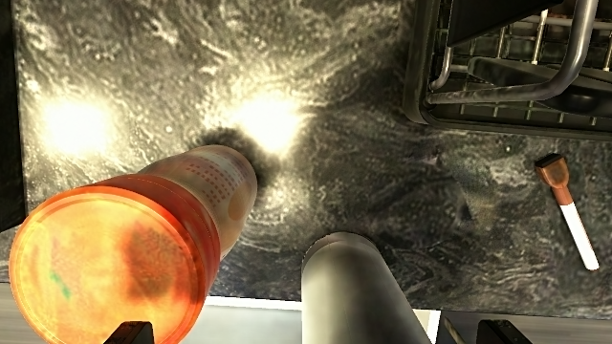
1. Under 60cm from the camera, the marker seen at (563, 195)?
Yep
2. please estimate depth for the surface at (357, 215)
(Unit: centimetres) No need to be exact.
About 30cm.
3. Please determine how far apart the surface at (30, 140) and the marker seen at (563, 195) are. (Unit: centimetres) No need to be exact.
That's roughly 46cm.
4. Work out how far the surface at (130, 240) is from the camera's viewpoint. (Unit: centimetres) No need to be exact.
Close to 12cm.
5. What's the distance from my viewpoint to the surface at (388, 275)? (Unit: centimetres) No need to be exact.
Close to 24cm.
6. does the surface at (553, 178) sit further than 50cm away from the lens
Nope
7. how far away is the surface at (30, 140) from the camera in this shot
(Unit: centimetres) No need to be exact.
Roughly 28cm.
